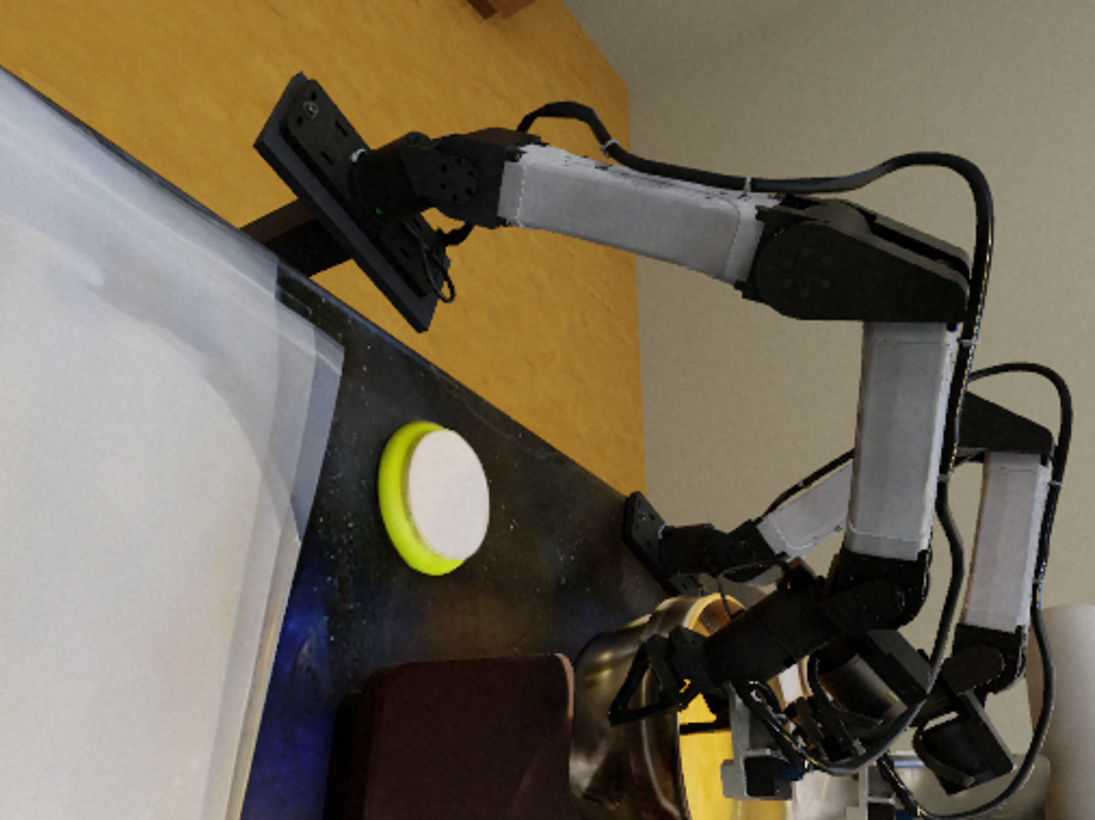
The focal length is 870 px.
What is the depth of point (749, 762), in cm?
69.3
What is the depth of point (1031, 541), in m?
0.86
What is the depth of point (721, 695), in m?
0.72
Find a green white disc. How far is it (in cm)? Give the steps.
Pixel: (416, 474)
Endpoints: (431, 422), (431, 574)
Apparent size = 574 - 422 = 152 px
Real size ≈ 13.4 cm
Distance = focal length * real size / apparent size = 870 * 13.4 / 152 = 76.7 cm
